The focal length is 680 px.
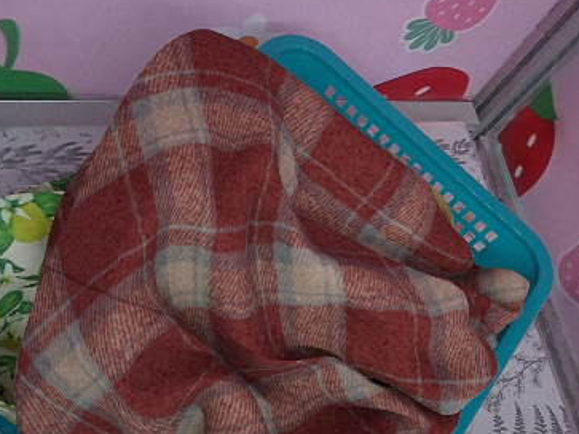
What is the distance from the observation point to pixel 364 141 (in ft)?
1.402

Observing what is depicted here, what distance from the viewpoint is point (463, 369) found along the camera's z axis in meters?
0.381

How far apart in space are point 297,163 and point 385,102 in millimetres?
116

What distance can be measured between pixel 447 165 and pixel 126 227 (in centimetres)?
26.0

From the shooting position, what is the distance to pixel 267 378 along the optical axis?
0.376 metres

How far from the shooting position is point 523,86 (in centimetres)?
64.8

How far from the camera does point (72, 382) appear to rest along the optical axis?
1.025ft

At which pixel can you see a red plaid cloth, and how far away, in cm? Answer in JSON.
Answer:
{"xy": [310, 307], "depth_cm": 37.0}

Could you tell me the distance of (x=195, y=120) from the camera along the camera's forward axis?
0.345 m

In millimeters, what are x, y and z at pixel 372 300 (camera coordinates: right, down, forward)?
(44, 45, 360)

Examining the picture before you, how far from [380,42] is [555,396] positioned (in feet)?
1.096

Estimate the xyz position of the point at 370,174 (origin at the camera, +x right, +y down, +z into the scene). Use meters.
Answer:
(0.051, -0.026, 0.430)

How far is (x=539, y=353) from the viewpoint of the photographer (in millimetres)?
570

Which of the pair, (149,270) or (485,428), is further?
(485,428)

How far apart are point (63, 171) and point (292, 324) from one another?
0.775 ft

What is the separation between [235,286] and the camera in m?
0.338

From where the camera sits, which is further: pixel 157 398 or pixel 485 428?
pixel 485 428

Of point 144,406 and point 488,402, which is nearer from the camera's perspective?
point 144,406
